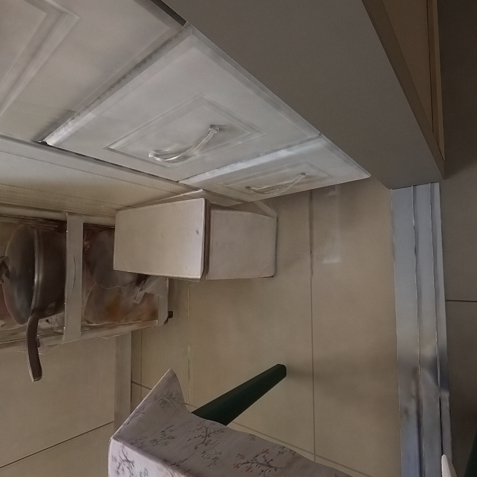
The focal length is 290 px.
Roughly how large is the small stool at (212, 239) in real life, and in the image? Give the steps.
True size ≈ 43.2 cm
Edges: (114, 235), (275, 243)
Apparent size = √((275 - 114)² + (243 - 235)²) = 161 px
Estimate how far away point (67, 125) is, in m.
0.36
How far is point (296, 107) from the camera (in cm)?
30.7
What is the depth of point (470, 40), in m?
0.55
